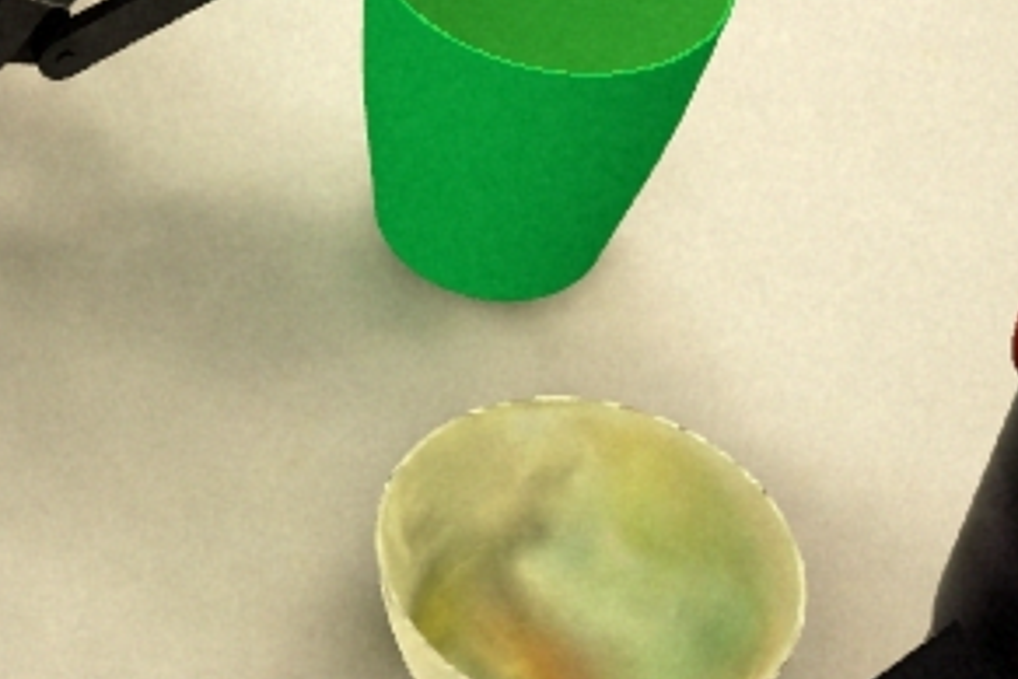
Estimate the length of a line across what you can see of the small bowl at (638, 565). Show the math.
Real span ≈ 8.1 cm
Edge pixels: (381, 581), (804, 581)
Span in pixels = 804 - 381 = 423 px
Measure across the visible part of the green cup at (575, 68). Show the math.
Real span ≈ 7.1 cm
Edge pixels: (364, 68), (706, 68)
Span in pixels = 706 - 364 = 342 px
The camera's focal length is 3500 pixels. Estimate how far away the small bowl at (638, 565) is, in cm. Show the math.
Depth = focal length × real span / span in pixels = 3500 × 8.1 / 423 = 67.0 cm
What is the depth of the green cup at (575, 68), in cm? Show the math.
Depth = focal length × real span / span in pixels = 3500 × 7.1 / 342 = 72.7 cm
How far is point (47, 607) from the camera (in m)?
0.681
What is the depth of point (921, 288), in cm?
78.4
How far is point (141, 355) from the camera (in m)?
0.734
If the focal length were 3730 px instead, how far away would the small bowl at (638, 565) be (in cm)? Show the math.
Depth = focal length × real span / span in pixels = 3730 × 8.1 / 423 = 71.4 cm
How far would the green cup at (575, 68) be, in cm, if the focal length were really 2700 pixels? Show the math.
Depth = focal length × real span / span in pixels = 2700 × 7.1 / 342 = 56.1 cm
